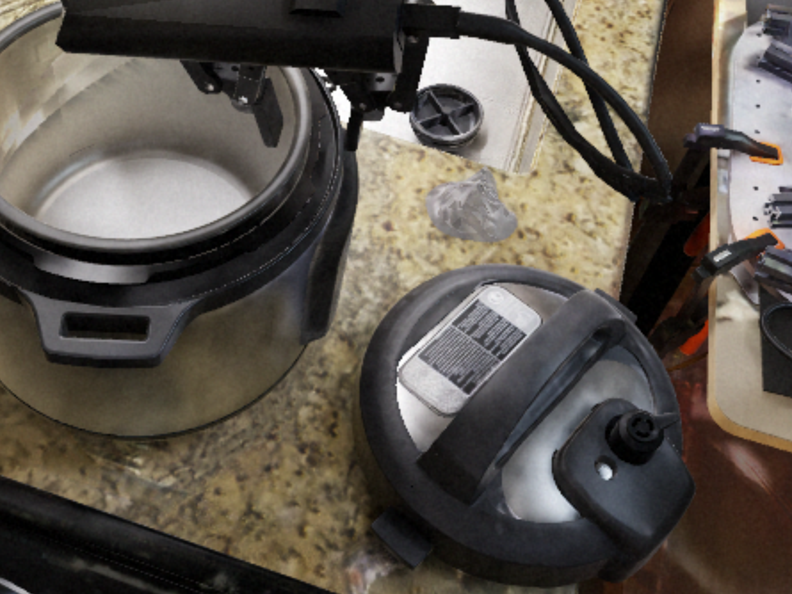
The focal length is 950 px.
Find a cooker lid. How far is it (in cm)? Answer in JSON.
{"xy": [522, 424], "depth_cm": 60.6}
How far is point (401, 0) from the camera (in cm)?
35.0
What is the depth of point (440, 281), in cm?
68.6
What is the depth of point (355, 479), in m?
0.632
